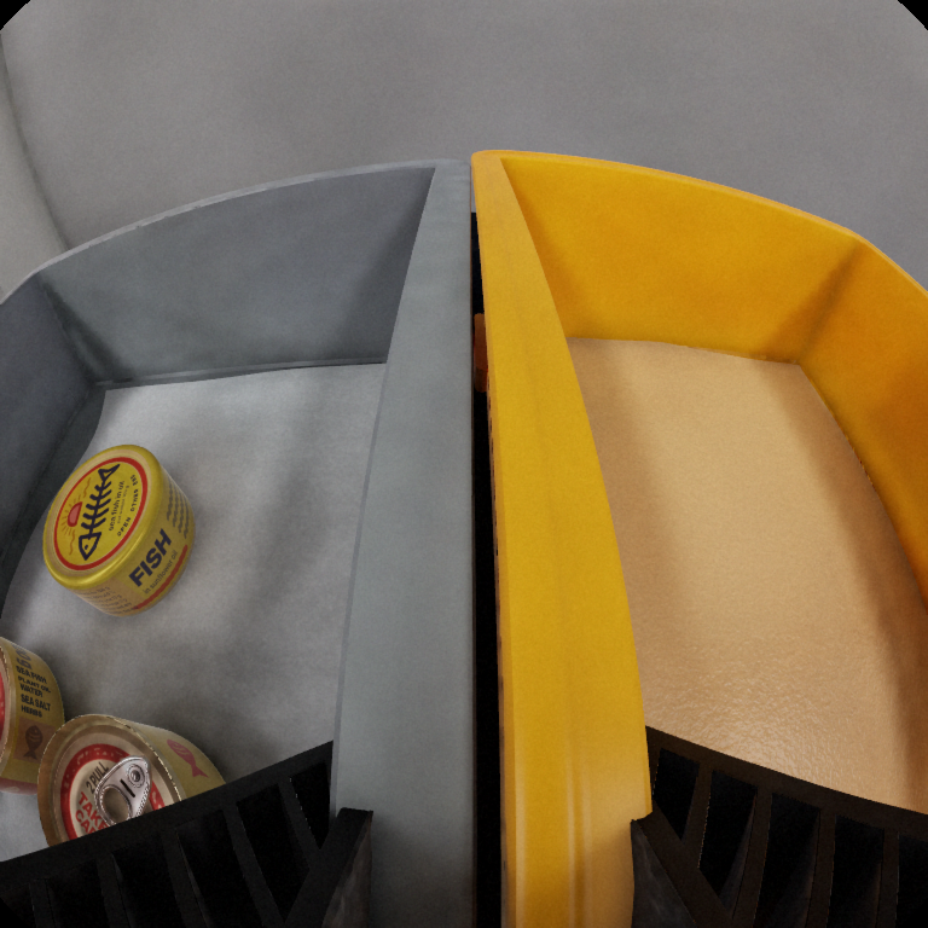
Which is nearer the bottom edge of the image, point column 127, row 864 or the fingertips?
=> point column 127, row 864
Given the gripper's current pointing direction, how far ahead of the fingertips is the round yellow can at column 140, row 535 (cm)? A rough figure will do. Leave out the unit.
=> 7
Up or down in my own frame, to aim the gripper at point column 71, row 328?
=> up
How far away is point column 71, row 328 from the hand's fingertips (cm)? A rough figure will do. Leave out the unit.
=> 34
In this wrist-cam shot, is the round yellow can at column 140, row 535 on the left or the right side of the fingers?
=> left
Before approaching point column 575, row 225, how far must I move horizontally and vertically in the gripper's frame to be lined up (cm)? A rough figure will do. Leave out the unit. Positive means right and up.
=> (+6, +19)
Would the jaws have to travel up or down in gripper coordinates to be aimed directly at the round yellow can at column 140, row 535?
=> up
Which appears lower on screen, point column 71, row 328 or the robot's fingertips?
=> the robot's fingertips
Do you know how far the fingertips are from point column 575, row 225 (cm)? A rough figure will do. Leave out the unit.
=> 23
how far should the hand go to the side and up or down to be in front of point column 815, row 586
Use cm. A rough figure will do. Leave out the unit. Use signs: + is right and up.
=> (+16, +0)
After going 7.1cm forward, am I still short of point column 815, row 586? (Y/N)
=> Y
